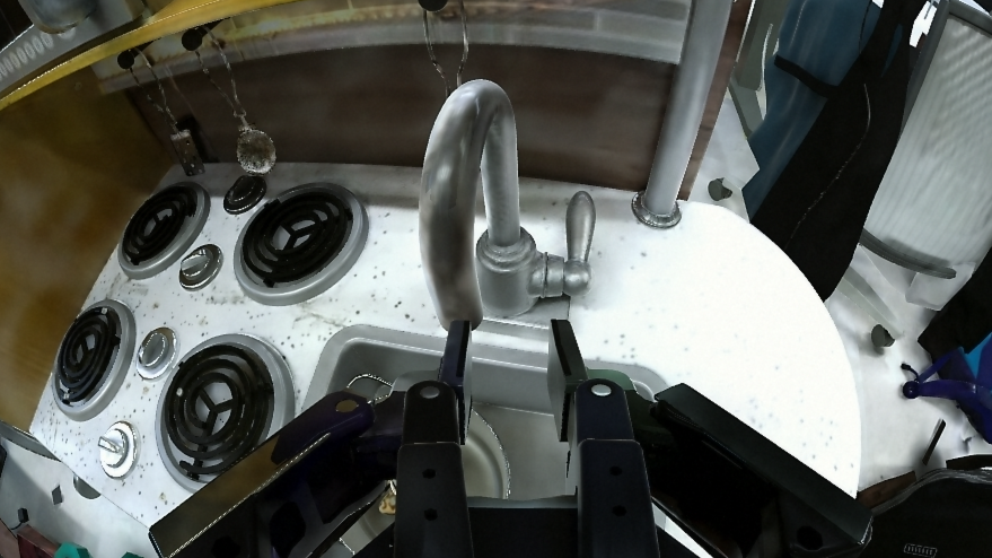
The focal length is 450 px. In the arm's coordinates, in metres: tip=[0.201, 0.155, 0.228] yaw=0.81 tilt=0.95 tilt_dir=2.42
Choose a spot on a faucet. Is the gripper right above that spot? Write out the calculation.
Faucet: at (445, 245)
Going straight down, the gripper lands at: (516, 463)
Offset right in the image ≈ -0.020 m
Offset up in the image ≈ 0.027 m
Image right, in the arm's axes = (cos(yaw), sin(yaw)) = (cos(0.81), sin(0.81)) = (0.689, 0.724)
Image up, in the arm's axes = (-sin(yaw), cos(yaw)) = (-0.724, 0.689)
Move = offset right × image right + offset up × image up = -0.020 × (0.689, 0.724) + 0.027 × (-0.724, 0.689) = (-0.033, 0.004) m
New position = tip + move = (0.201, 0.155) + (-0.033, 0.004) = (0.168, 0.159) m
Length of the move = √((-0.033)² + 0.004²) = 0.033 m
Lined up (within 0.02 m)? 0.033 ≥ 0.02, so no
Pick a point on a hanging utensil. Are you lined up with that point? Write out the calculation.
Hanging utensil: at (257, 151)
Going straight down, the gripper lands at: (516, 463)
Offset right in the image ≈ -0.223 m
Offset up in the image ≈ 0.231 m
Image right, in the arm's axes = (cos(yaw), sin(yaw)) = (cos(0.81), sin(0.81)) = (0.689, 0.724)
Image up, in the arm's axes = (-sin(yaw), cos(yaw)) = (-0.724, 0.689)
Move = offset right × image right + offset up × image up = -0.223 × (0.689, 0.724) + 0.231 × (-0.724, 0.689) = (-0.321, -0.002) m
New position = tip + move = (0.201, 0.155) + (-0.321, -0.002) = (-0.120, 0.153) m
Length of the move = √((-0.321)² + (-0.002)²) = 0.321 m
Lined up (within 0.02 m)? 0.321 ≥ 0.02, so no
